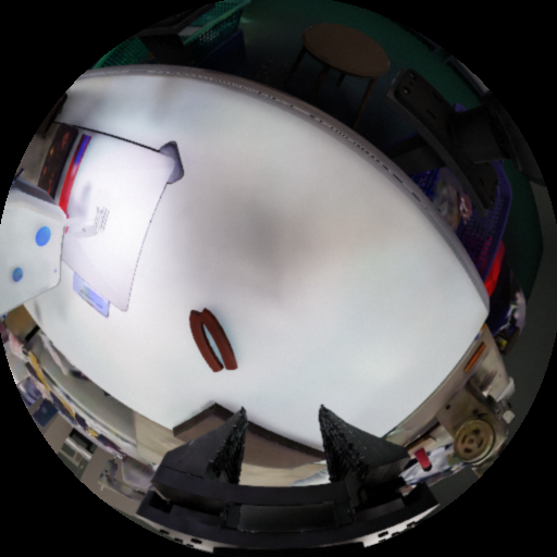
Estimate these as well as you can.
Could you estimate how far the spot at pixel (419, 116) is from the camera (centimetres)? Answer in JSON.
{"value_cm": 11.3}
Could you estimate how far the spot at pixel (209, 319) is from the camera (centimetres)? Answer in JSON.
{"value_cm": 17.3}
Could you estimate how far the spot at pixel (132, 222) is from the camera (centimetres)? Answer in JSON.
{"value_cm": 15.1}
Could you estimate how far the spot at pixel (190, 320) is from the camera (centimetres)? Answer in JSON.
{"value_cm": 17.3}
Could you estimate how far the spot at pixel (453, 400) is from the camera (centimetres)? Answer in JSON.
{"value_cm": 28.2}
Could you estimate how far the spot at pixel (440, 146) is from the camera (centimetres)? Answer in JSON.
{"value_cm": 12.6}
